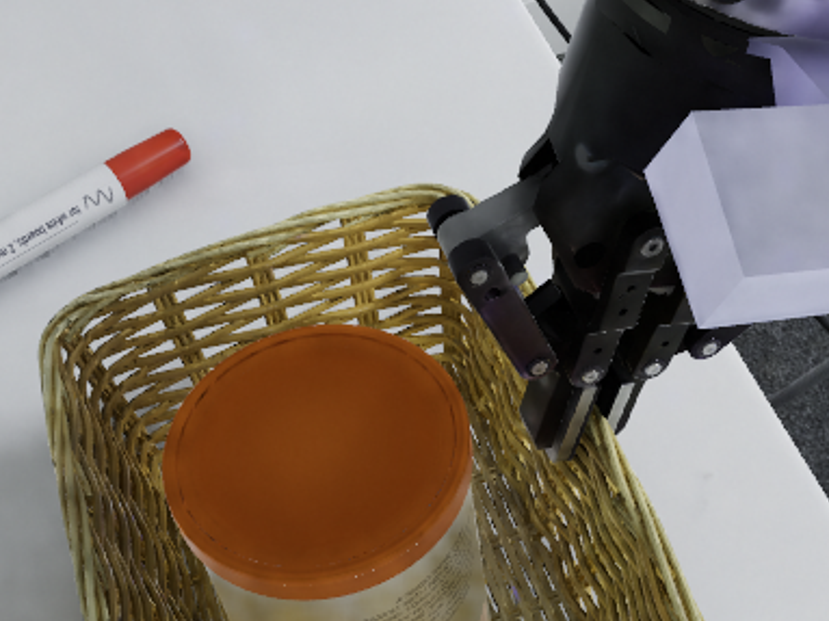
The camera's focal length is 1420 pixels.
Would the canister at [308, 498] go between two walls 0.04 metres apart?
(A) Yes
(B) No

(B) No

